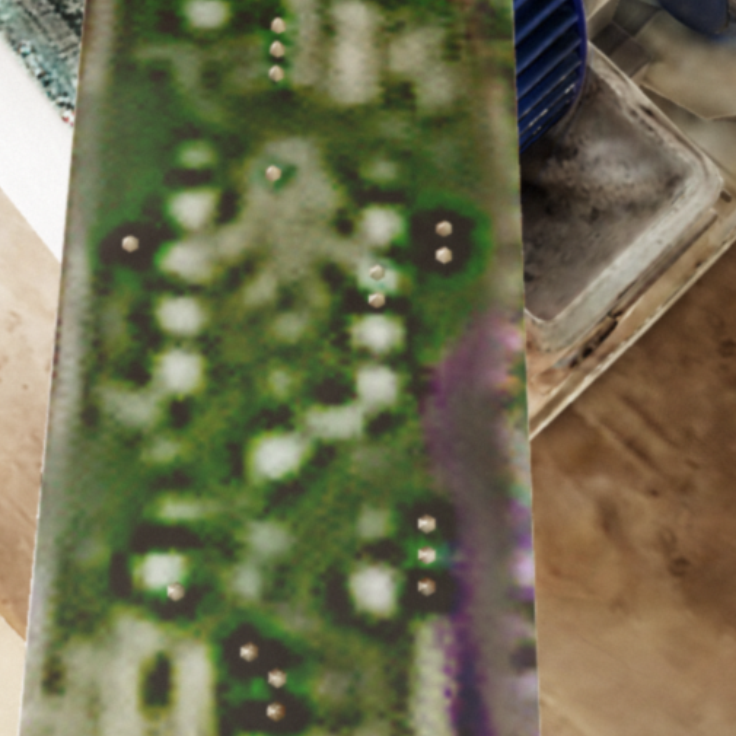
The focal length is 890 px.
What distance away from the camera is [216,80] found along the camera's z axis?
0.086 metres

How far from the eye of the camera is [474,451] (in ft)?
0.253

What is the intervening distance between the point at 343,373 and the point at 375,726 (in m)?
0.030

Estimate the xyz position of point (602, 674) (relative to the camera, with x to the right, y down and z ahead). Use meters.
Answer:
(0.113, 0.147, 0.427)

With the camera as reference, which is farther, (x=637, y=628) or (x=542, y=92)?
(x=637, y=628)

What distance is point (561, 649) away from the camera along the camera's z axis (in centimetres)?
43.1

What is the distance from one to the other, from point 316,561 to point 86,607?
1.9 centimetres

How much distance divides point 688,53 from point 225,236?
435 mm

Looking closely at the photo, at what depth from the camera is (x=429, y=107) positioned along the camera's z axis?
8.6 centimetres

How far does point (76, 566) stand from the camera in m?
0.073

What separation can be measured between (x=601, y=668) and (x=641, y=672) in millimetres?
19

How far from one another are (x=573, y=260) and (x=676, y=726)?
0.228 metres

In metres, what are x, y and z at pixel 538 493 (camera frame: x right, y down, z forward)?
(0.086, 0.063, 0.450)

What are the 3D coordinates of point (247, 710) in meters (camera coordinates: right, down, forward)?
(-0.010, 0.028, 0.071)

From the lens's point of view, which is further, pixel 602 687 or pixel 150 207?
pixel 602 687

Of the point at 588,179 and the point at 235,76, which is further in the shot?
the point at 588,179

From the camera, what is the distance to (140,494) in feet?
0.246

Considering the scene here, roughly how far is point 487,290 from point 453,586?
0.026m

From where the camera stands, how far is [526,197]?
419 millimetres

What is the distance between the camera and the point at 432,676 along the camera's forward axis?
7.2 centimetres

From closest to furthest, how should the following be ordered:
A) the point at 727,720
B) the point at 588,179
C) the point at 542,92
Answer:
the point at 542,92
the point at 588,179
the point at 727,720

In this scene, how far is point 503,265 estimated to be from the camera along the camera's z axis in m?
0.082

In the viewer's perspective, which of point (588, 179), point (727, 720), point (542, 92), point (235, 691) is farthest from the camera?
point (727, 720)
